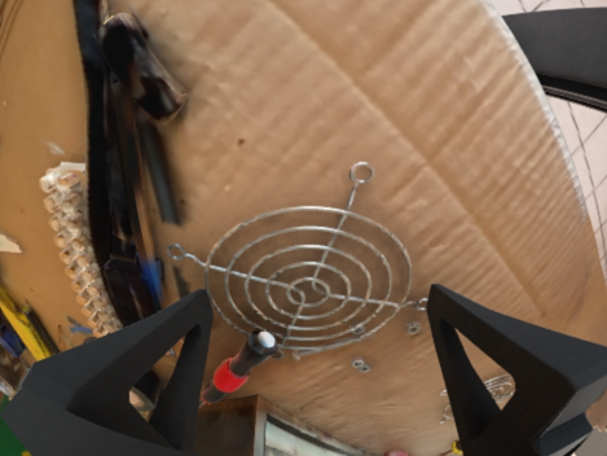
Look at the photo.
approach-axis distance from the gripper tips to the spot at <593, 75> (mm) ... 149
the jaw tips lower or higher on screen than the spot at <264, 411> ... higher
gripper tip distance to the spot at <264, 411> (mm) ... 115
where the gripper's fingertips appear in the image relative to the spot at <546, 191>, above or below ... below
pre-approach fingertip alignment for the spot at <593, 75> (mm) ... right by 295 / up by 114
